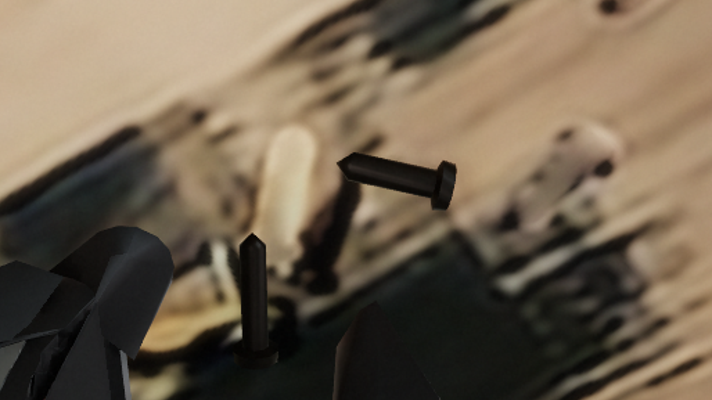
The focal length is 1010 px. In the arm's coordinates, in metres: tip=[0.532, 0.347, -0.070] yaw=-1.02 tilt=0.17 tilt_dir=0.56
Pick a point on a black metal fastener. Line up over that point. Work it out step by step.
Black metal fastener: at (254, 285)
Where the gripper would land: (248, 328)
Error right in the picture ≈ 0.001 m
Error up in the picture ≈ 0.007 m
Picture right, in the arm's axes = (cos(yaw), sin(yaw)) = (cos(-1.02), sin(-1.02)) = (0.523, -0.852)
Picture up, in the arm's axes = (-sin(yaw), cos(yaw)) = (0.852, 0.523)
Move = error right * picture right + error up * picture up = 0.001 * (0.523, -0.852) + 0.007 * (0.852, 0.523) = (0.006, 0.003) m
New position = tip + move = (0.532, 0.347) + (0.006, 0.003) = (0.538, 0.350) m
Length of the move = sqrt(0.006^2 + 0.003^2) = 0.007 m
Lined up before moving (within 0.02 m)? 0.007 < 0.02, so yes
